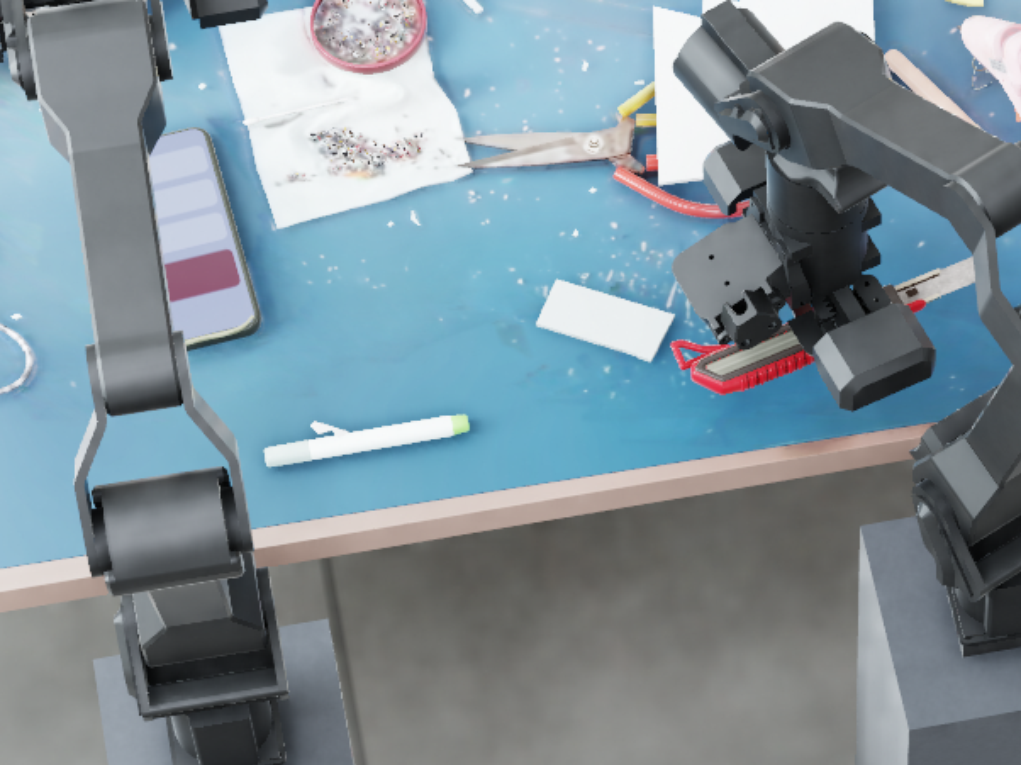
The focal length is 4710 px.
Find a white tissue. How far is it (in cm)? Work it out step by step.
Pixel: (334, 133)
Edges: (247, 128), (433, 77)
Span in pixels = √((433 - 247)² + (128 - 77)²) = 193 px
Physical span ≈ 12.1 cm
Distance from the camera = focal length · physical span / span in pixels = 4710 · 12.1 / 193 = 295.3 cm
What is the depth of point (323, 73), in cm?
295.9
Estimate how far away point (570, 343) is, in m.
2.86
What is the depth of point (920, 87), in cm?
293.3
